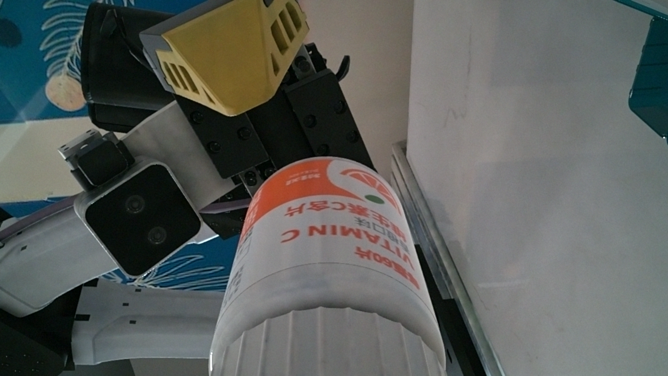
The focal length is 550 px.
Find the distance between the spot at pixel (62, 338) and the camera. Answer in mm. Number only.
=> 452
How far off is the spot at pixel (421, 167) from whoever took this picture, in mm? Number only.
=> 668
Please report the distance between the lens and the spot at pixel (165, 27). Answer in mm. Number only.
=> 189
